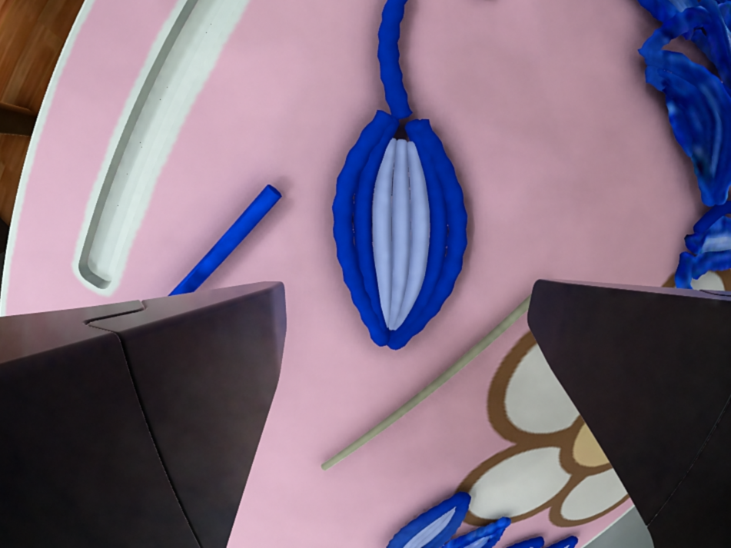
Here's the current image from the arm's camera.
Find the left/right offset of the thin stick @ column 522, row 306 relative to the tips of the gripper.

right by 47 mm

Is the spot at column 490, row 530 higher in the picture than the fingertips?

no

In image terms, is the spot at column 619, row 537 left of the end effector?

no

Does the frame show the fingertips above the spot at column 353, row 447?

yes

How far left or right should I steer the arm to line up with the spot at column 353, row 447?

left by 9 mm

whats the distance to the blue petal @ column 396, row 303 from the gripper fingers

approx. 43 mm

